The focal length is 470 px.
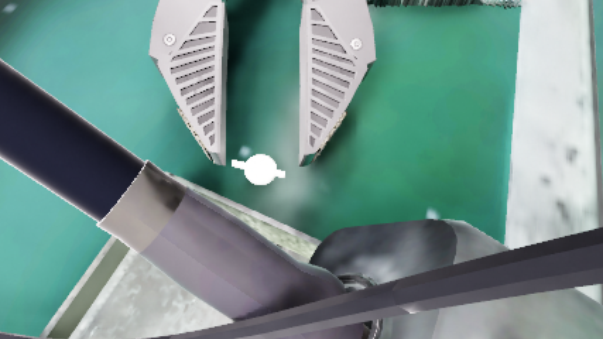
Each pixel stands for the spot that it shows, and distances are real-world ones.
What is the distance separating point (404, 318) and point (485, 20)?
0.749 ft

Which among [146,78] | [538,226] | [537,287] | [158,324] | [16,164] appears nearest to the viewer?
[537,287]

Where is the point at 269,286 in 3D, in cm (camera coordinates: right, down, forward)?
(-0.7, 2.5, 9.9)

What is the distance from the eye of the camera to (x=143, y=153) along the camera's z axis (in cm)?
21.4

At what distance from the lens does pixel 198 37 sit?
187mm

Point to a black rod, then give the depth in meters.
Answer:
[12, 116], 0.082 meters

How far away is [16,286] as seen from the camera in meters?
0.179

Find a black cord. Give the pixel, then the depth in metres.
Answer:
[599,249], 0.039 metres

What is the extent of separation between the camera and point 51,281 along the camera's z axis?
0.594 ft

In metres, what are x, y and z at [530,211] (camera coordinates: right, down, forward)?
(0.102, 0.018, 0.213)

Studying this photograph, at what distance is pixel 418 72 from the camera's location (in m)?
0.252

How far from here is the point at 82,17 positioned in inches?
10.03

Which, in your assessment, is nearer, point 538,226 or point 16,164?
point 16,164

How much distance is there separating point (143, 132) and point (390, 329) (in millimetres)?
160

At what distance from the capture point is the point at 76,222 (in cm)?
19.4

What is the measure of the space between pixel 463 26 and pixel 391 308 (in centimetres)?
24.8

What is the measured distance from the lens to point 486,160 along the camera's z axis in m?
0.226

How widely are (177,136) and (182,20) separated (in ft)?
0.184

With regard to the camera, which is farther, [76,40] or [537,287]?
[76,40]
